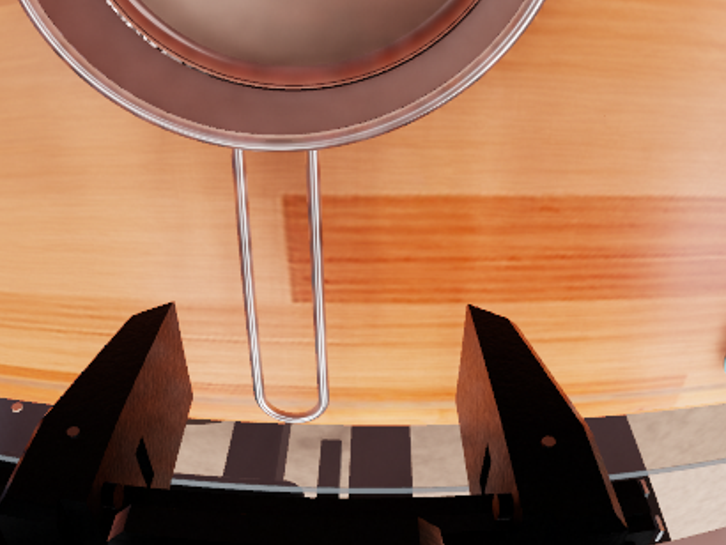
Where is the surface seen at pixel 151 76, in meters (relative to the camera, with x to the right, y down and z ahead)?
(-0.040, -0.036, 0.109)

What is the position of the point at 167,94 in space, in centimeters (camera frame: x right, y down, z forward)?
(-3.6, -3.2, 10.8)

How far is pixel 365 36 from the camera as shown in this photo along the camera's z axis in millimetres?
122

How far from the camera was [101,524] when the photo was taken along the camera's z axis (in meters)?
0.077

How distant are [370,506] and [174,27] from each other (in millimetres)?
101

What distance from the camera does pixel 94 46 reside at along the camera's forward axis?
10.2cm

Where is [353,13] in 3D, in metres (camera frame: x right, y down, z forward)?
(-0.002, -0.052, 0.119)

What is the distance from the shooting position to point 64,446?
80 millimetres

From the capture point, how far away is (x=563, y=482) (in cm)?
7.7

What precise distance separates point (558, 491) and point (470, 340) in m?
0.041

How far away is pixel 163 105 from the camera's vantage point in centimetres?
10.5

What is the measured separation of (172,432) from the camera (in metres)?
0.113

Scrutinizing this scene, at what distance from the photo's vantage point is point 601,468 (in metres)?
0.079

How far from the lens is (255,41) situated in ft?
0.402
